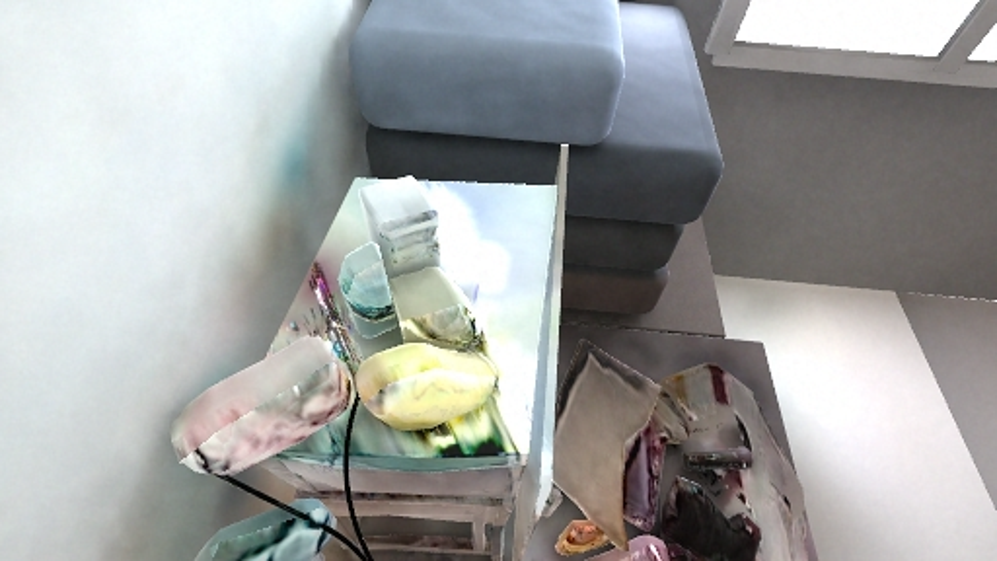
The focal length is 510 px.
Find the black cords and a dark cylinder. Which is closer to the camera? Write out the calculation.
Black cords: at (345, 460), depth ≈ 37.8 cm
Dark cylinder: at (715, 456), depth ≈ 83.2 cm
Comparison: 37.8 < 83.2
Closer: black cords
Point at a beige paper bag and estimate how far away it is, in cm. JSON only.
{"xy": [596, 402], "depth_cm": 84.8}
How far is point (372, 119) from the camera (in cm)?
70.2
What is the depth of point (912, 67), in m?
1.048
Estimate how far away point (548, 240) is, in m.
0.527
